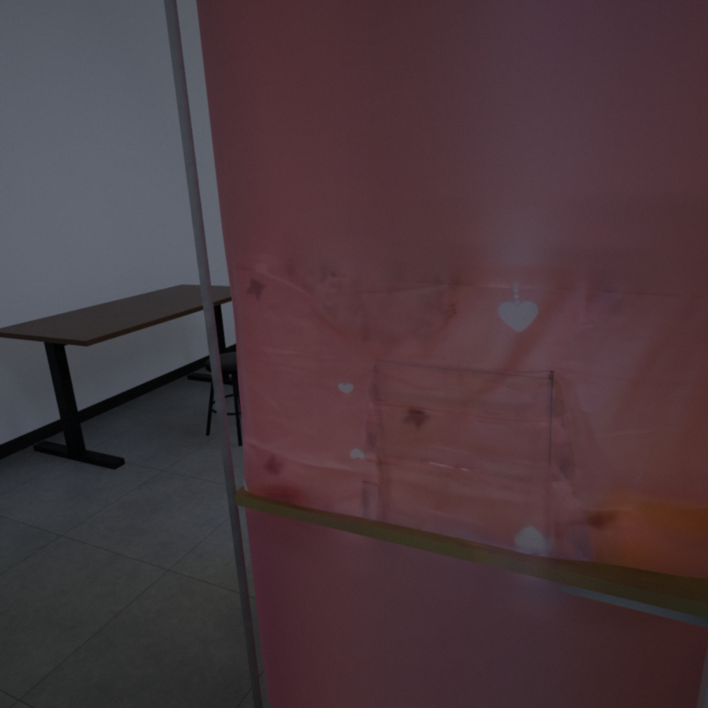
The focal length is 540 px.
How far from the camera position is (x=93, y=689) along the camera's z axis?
158.0 centimetres

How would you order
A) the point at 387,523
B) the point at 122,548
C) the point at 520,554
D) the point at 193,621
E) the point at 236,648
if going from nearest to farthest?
1. the point at 520,554
2. the point at 387,523
3. the point at 236,648
4. the point at 193,621
5. the point at 122,548

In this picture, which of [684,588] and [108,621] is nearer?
[684,588]

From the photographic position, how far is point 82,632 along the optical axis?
1794 mm

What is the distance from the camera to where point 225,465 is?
1144 millimetres

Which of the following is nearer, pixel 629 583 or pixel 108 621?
pixel 629 583

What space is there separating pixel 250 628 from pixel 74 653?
2.742ft

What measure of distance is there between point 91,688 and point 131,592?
401 mm

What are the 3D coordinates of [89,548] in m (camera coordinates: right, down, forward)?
(-1.087, 0.800, 2.229)

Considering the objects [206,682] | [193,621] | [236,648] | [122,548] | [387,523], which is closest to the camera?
[387,523]

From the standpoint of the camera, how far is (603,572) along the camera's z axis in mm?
884

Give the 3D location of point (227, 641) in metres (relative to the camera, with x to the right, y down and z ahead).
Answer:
(-0.402, 0.917, 1.727)

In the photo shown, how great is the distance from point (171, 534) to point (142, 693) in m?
0.78

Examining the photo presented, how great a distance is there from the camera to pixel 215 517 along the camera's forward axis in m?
2.40

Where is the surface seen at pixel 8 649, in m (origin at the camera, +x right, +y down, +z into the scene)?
(-1.107, 0.947, 1.738)

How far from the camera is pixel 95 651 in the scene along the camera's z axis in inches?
67.48

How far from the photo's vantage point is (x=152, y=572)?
2.07 m

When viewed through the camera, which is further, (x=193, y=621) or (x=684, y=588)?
(x=193, y=621)

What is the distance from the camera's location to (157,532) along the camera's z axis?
2.31m

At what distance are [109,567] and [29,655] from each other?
1.368 ft

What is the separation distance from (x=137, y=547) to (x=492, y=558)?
1.76 meters

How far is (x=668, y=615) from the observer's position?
0.87 metres

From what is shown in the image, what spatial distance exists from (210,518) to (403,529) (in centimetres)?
160.6
